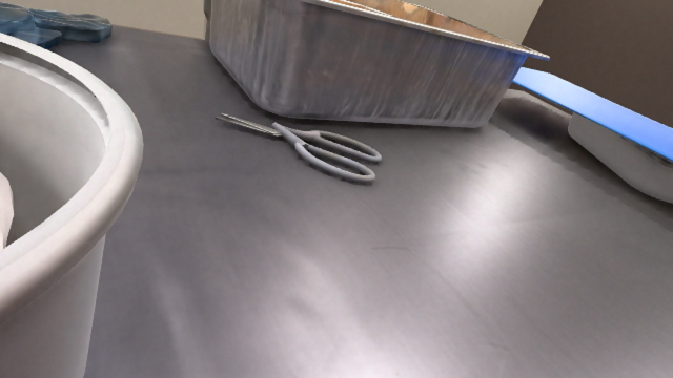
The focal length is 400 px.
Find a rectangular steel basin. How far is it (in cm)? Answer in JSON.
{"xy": [346, 55], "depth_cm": 49.6}
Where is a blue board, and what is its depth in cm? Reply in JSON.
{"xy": [612, 113], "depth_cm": 82.8}
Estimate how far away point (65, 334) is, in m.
0.13
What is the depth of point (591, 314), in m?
0.35
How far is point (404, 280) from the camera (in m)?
0.32
